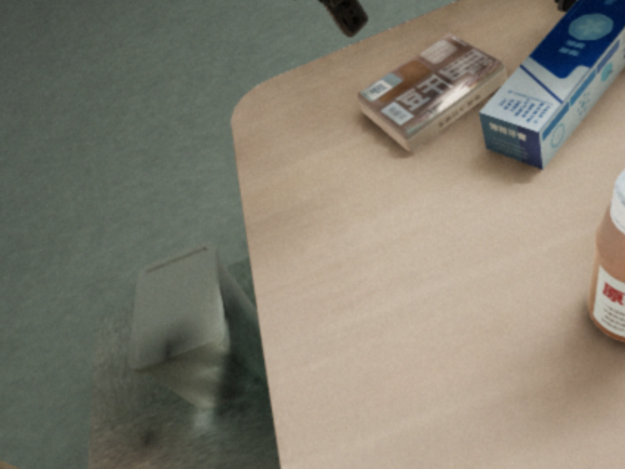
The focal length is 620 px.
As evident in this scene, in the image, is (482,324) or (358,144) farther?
(358,144)

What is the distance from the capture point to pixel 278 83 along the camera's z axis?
67.4cm

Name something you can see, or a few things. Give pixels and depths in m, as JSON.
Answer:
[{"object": "brown package", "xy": [460, 82], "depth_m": 0.541}]

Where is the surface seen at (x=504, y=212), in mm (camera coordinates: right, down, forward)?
(151, -17, 472)

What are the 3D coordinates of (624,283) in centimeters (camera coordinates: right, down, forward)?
(17.3, 2.7, 33.1)

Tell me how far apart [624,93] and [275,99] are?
1.120 ft

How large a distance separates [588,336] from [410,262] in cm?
14.0

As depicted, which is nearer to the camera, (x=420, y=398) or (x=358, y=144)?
(x=420, y=398)

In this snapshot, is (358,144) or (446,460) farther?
(358,144)

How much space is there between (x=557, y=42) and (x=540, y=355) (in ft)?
0.879

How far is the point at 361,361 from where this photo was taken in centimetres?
44.1

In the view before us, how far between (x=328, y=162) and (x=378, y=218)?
0.298 ft

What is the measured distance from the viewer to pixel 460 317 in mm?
433

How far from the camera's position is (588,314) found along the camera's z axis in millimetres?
401

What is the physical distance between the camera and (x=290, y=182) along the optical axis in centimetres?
57.5

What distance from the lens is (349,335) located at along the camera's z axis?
1.500 feet

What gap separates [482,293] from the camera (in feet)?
1.437

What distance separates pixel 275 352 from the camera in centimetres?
47.1
